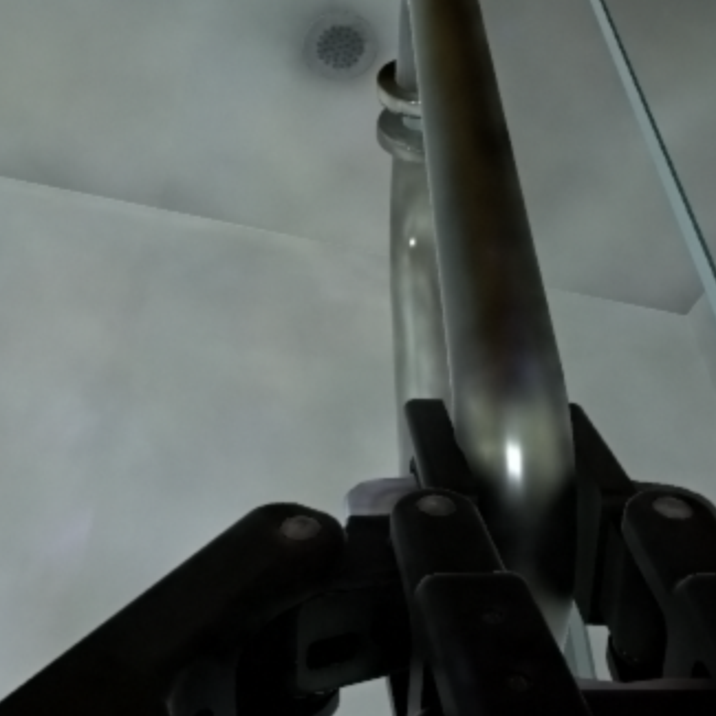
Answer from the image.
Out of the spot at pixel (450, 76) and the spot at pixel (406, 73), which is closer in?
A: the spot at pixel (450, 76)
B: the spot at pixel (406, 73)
A
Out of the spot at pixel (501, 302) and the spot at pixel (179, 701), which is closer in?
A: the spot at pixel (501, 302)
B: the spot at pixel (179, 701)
B
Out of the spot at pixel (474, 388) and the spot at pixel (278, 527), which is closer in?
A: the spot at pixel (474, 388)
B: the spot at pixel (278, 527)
B
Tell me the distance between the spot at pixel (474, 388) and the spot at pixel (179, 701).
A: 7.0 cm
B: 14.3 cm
A
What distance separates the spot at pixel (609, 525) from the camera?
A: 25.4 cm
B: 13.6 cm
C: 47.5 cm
B
